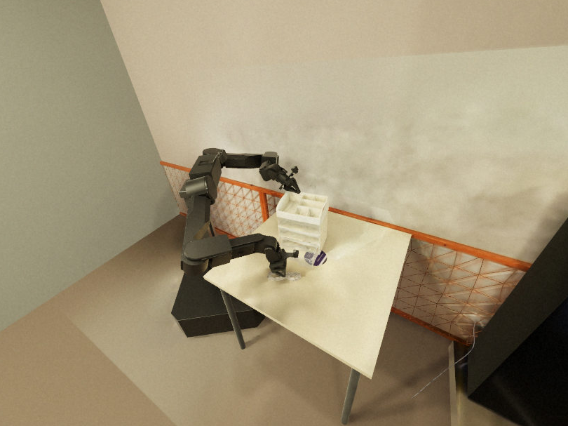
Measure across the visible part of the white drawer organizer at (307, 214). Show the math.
Real size ≈ 37.7 cm
Edge pixels: (298, 265), (303, 192)
Size in the image = sqrt((303 - 298)^2 + (265 - 192)^2) = 73 px
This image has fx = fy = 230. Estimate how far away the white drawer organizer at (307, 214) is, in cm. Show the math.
Depth = focal length * real size / size in the image = 230 * 37.7 / 73 = 118.8 cm
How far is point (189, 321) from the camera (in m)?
1.47
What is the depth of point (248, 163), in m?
1.43
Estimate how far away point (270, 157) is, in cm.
132.7
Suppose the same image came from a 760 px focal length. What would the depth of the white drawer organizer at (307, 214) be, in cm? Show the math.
Depth = focal length * real size / size in the image = 760 * 37.7 / 73 = 392.5 cm
